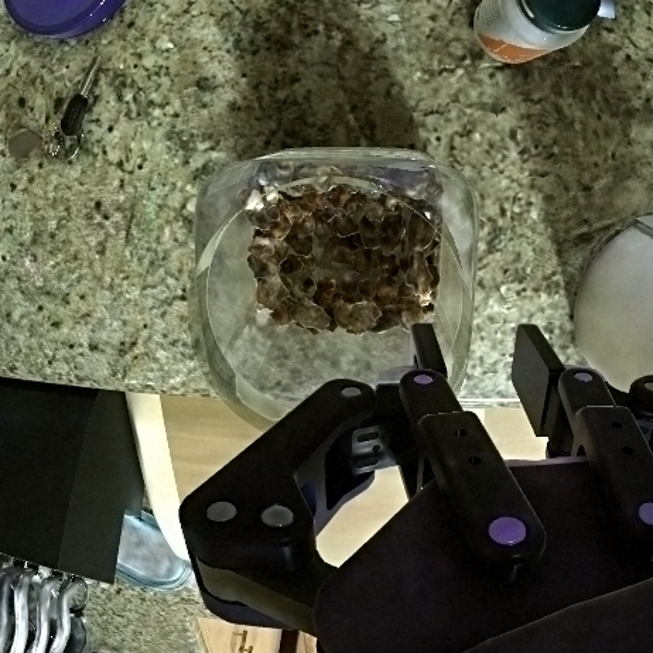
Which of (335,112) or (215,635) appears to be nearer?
(335,112)

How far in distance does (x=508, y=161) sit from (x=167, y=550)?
2.023ft

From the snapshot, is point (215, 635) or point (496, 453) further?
point (215, 635)

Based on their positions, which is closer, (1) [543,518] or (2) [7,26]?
(1) [543,518]

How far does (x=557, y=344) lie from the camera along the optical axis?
0.363m

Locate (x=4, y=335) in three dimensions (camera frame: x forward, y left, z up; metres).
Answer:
(0.404, 0.288, -0.012)

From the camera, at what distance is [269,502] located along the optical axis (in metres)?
0.086

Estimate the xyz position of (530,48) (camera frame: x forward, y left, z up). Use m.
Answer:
(0.231, -0.106, 0.147)

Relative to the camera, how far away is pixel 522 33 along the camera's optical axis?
0.216 meters

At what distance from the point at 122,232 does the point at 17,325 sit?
0.468ft

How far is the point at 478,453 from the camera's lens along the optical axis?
0.089 meters

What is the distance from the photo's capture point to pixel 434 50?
29.5 cm

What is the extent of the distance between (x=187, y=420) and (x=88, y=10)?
0.387 meters

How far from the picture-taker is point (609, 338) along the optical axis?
29.0 centimetres

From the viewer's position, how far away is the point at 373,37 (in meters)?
0.295

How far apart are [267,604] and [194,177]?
12.23 inches

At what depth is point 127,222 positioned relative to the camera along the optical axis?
1.169ft
